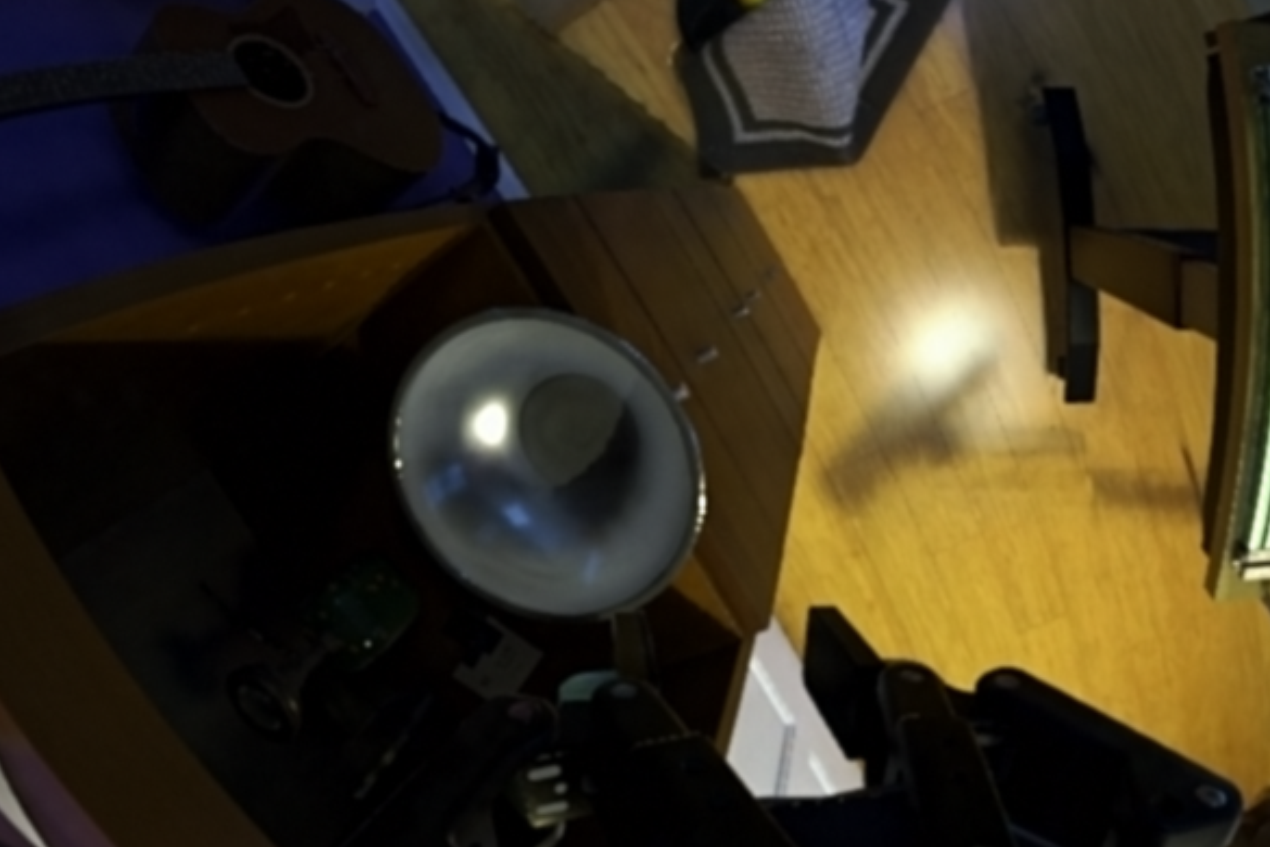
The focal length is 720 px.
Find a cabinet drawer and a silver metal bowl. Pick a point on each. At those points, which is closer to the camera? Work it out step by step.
Cabinet drawer: at (691, 242), depth ≈ 79.0 cm
Silver metal bowl: at (500, 474), depth ≈ 48.8 cm
Depths: 48.8 < 79.0
Answer: silver metal bowl
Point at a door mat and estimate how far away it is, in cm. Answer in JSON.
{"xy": [763, 85], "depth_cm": 117.1}
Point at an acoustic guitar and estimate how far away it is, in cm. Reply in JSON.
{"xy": [192, 87], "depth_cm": 53.7}
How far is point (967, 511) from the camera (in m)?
1.51
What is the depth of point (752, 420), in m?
0.69
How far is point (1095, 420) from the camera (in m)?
1.32
